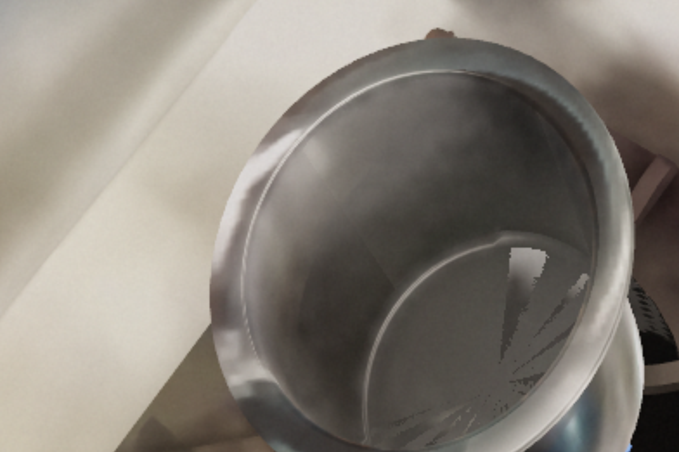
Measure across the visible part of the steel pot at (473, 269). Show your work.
Physical span ≈ 20.1 cm
Opposite edges: (209, 311), (630, 282)
Span in the image = √((630 - 209)² + (311 - 282)²) = 422 px
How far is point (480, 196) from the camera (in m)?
1.01
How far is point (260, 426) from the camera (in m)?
0.82
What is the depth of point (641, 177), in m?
1.05
